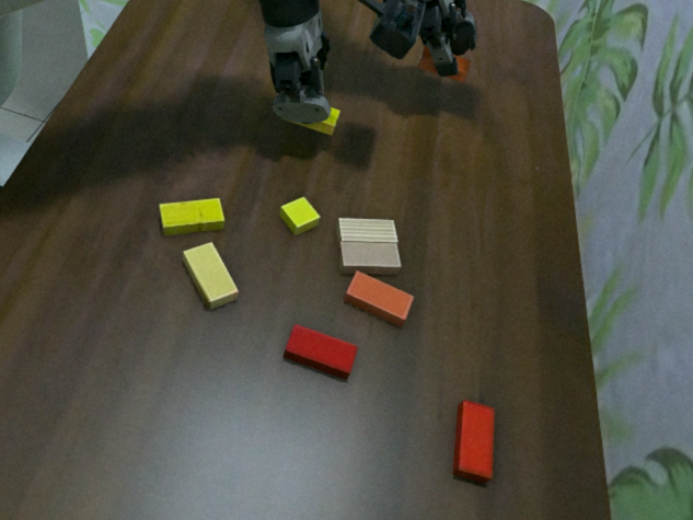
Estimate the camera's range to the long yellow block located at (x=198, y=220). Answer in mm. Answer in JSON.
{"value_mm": 563}
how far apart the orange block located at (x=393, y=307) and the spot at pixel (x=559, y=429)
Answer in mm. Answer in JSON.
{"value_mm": 183}
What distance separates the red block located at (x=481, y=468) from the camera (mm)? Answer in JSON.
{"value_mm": 488}
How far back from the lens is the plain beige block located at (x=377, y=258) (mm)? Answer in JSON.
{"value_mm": 585}
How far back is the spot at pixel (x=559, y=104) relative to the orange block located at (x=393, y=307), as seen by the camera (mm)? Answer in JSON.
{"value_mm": 265}
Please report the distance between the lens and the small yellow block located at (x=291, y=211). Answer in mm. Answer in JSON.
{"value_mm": 595}
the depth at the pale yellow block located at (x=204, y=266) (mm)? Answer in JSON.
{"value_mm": 536}
